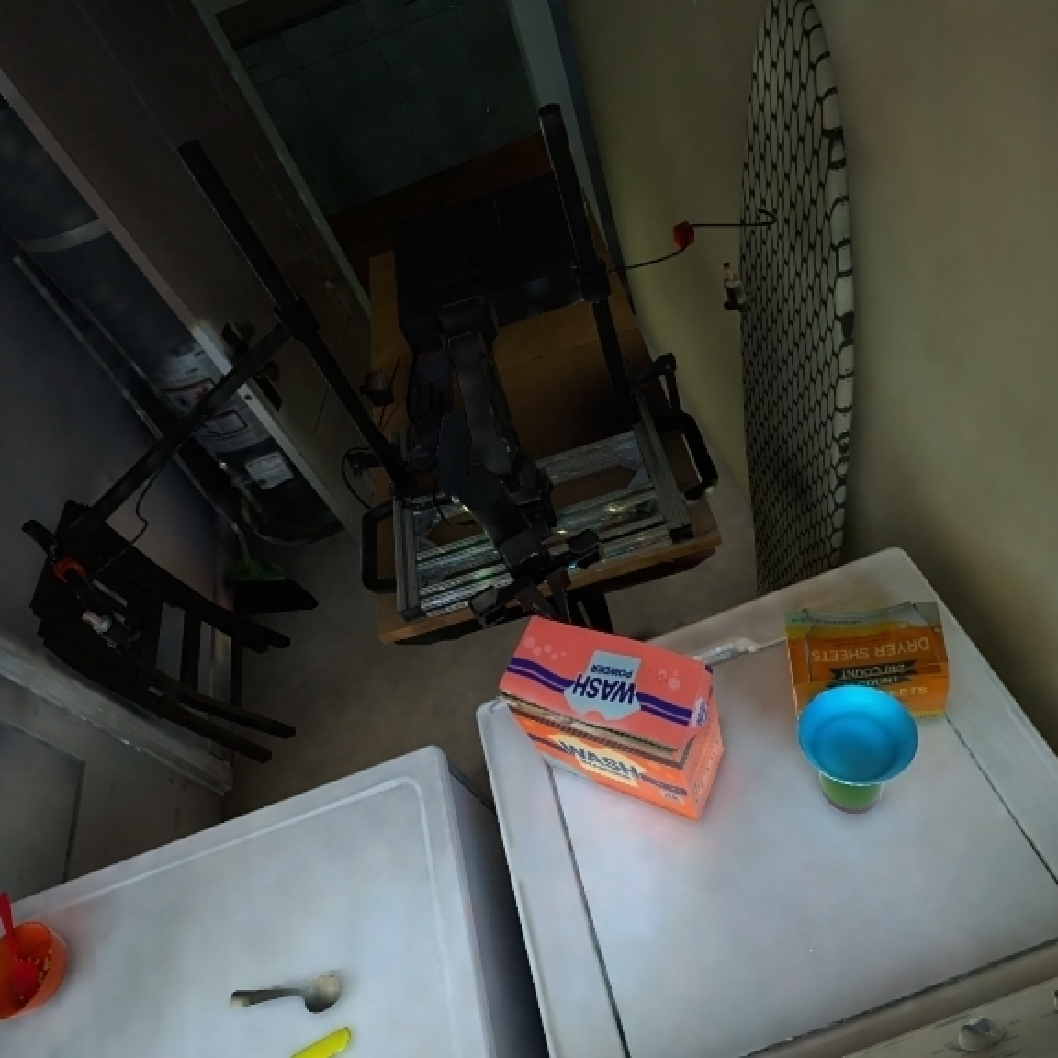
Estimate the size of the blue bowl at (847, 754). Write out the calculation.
True size: about 12.6 cm
Edge pixels: (797, 735), (917, 735)
Size in the image = 917 - 797 = 120 px
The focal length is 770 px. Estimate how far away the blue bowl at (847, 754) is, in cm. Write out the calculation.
Distance from the camera = focal length * true size / size in the image = 770 * 12.6 / 120 = 80.8 cm
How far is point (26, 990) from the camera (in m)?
1.071
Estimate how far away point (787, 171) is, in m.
1.116
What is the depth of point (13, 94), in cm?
139.4
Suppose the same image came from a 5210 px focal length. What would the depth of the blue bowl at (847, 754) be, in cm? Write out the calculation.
Distance from the camera = focal length * true size / size in the image = 5210 * 12.6 / 120 = 547.0 cm
